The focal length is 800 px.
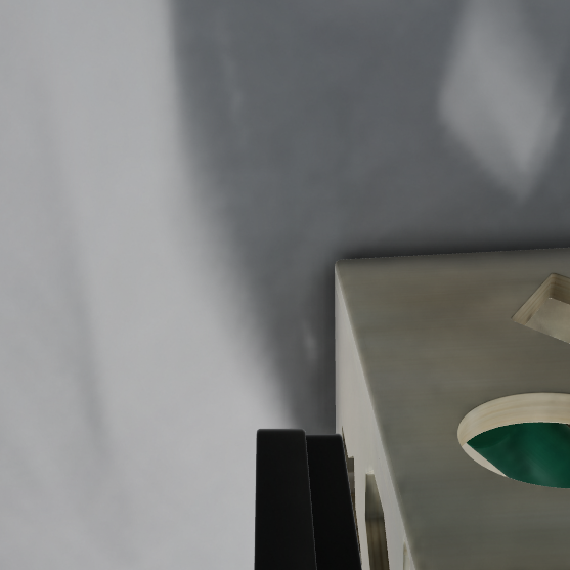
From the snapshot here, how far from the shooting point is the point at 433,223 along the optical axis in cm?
27.4

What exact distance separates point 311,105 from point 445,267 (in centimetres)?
7.1

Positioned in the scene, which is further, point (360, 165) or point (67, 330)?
point (67, 330)

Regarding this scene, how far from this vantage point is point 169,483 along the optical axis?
32.1 cm

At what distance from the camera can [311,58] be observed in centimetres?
24.6

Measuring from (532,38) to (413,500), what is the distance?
0.497 ft

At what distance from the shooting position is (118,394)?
0.983 feet

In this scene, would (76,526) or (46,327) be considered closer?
(46,327)

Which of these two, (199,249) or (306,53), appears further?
(199,249)

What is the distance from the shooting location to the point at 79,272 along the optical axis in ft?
0.903

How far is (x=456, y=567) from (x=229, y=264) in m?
0.145

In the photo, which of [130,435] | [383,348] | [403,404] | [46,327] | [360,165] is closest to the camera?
[403,404]

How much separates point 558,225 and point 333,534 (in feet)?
0.675

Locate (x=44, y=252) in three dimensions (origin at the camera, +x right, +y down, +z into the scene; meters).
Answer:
(-0.083, -0.011, 0.271)

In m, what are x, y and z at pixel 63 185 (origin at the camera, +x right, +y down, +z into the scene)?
(-0.073, -0.033, 0.260)

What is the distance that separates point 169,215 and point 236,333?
52 millimetres

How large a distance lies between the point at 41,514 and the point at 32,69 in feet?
0.594

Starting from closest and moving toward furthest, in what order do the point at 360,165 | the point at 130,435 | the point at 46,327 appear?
the point at 360,165
the point at 46,327
the point at 130,435

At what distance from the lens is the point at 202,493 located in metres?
0.324

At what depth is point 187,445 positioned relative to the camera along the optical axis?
31.3cm

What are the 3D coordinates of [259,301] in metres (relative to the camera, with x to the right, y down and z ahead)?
(-0.009, 0.006, 0.285)

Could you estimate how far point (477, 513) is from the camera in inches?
6.67

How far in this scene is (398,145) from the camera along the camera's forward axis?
0.855 ft
